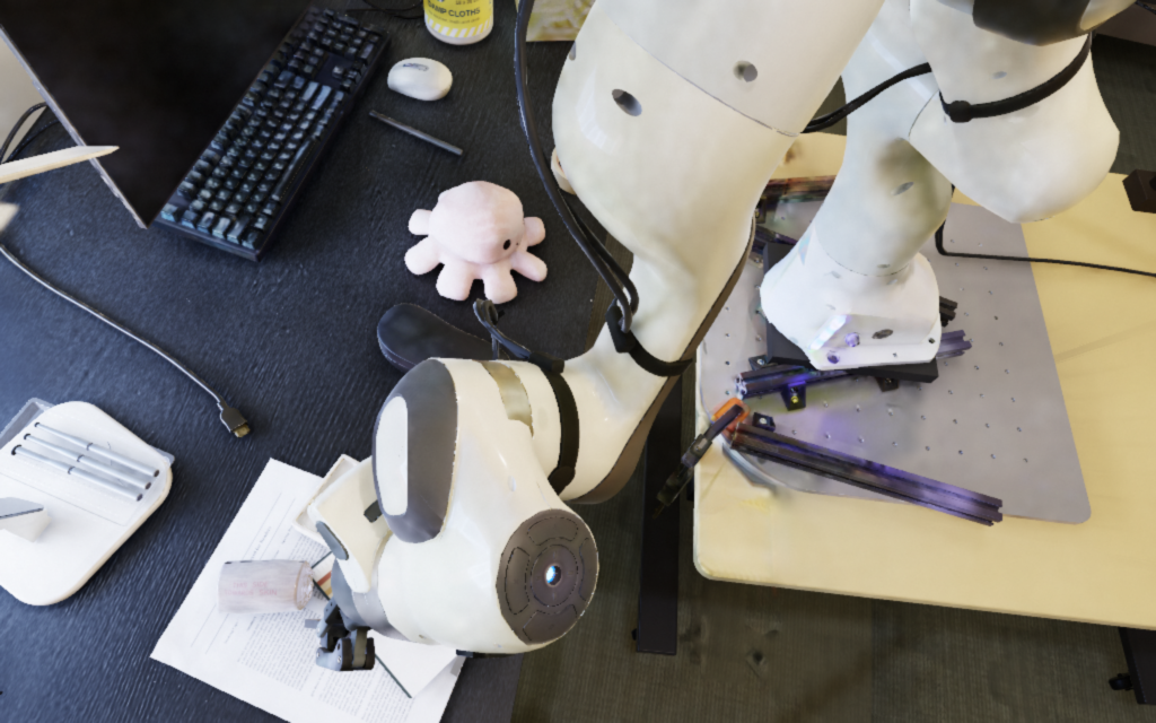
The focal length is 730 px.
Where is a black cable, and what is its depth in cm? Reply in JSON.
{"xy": [239, 427], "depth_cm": 80.7}
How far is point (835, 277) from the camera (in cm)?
77.4
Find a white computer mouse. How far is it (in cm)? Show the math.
Position in the image: (434, 76)
Edge pixels: (388, 79), (451, 79)
Apparent span = 451 - 388 = 63 px
True span: about 9.2 cm
Distance from the camera = focal length * true span / apparent span = 730 * 9.2 / 63 = 106.6 cm
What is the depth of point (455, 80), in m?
1.10
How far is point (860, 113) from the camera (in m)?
0.64
